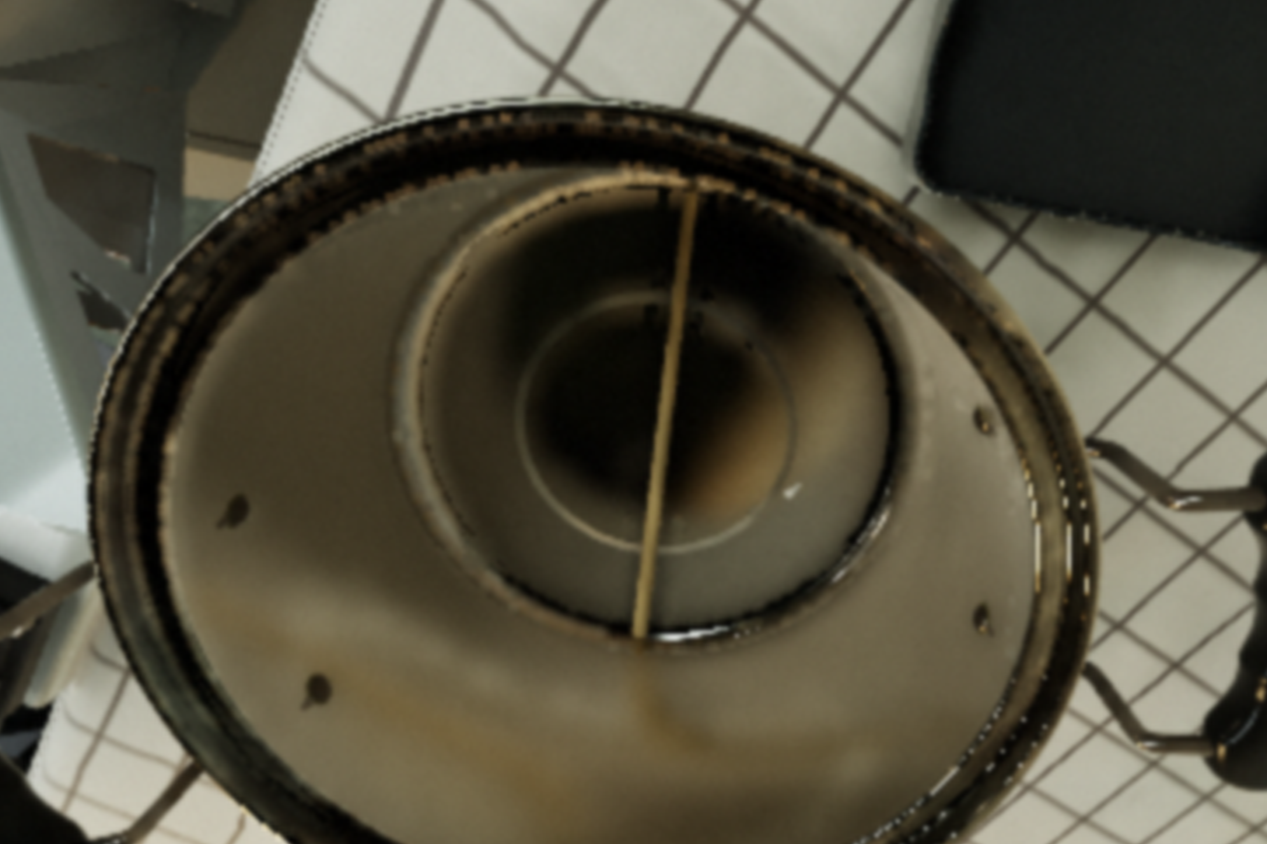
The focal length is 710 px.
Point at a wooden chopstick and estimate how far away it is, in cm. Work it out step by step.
Pixel: (645, 597)
Opposite edges: (639, 637), (690, 193)
Span in the image = √((690 - 639)² + (637 - 193)²) = 447 px
True span ≈ 18.1 cm
Distance = focal length · true span / span in the image = 710 · 18.1 / 447 = 28.7 cm
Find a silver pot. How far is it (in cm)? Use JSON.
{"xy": [799, 705], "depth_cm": 26.4}
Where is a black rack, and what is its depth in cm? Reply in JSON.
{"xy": [1198, 26], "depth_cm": 22.4}
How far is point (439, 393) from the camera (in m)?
0.274
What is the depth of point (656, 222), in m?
0.249
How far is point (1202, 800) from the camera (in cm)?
36.3
